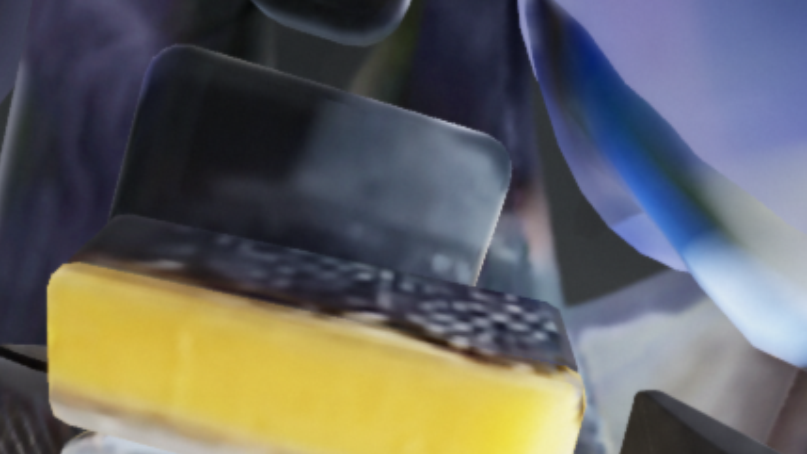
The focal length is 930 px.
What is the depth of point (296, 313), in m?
0.123
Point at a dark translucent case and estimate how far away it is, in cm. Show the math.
Position in the image: (407, 170)
Edge pixels: (129, 128), (497, 220)
Apparent size = √((497 - 129)² + (220 - 128)²) = 379 px
True size ≈ 5.9 cm
Distance = focal length × true size / apparent size = 930 × 5.9 / 379 = 14.5 cm
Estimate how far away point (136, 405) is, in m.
0.125
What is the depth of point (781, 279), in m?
0.072
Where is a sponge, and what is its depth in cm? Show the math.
Position in the image: (226, 341)
Edge pixels: (47, 293), (577, 435)
Apparent size = √((577 - 47)² + (435 - 293)²) = 549 px
True size ≈ 7.2 cm
Distance = focal length × true size / apparent size = 930 × 7.2 / 549 = 12.2 cm
